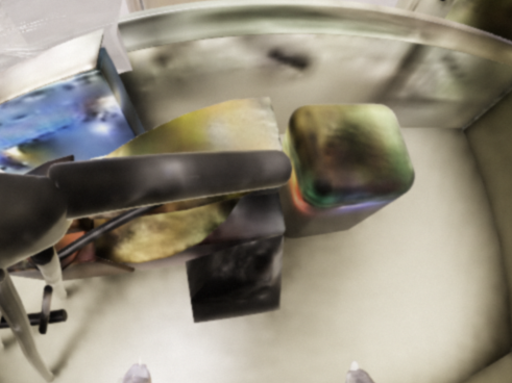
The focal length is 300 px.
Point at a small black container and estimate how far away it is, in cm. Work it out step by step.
Pixel: (224, 285)
Endpoints: (188, 287), (281, 272)
Apparent span = sqrt((281 - 188)**2 + (287 - 272)**2) = 94 px
True span ~ 5.5 cm
Distance from the camera = focal length * true span / apparent span = 300 * 5.5 / 94 = 17.6 cm
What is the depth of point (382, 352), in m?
0.261
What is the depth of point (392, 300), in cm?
27.3
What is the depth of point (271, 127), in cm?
16.9
